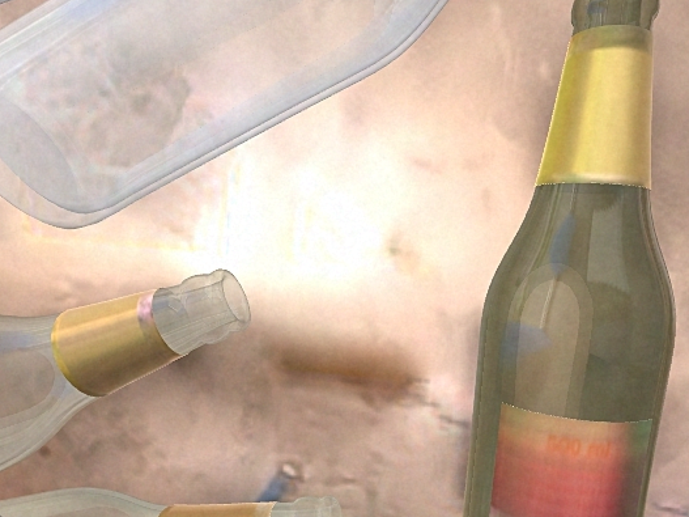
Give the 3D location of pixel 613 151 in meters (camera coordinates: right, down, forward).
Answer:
(0.093, -0.035, 0.175)

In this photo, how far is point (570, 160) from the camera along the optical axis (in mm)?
182

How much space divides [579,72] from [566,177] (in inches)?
1.43

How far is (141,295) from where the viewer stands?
213 mm

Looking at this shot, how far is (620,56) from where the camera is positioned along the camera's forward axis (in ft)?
0.583

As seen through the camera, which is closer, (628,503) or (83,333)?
(628,503)

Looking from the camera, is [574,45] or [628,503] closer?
[628,503]

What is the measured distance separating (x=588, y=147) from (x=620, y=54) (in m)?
0.031

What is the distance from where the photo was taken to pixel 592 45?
183 millimetres

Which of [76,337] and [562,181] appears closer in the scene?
[562,181]

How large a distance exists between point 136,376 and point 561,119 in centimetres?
19.4

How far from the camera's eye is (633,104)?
177mm

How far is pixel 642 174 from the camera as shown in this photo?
17.7 centimetres

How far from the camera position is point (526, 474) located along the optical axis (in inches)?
6.75

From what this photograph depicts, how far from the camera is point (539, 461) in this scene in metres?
0.169

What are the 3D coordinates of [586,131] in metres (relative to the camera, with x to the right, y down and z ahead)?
(0.085, -0.042, 0.180)
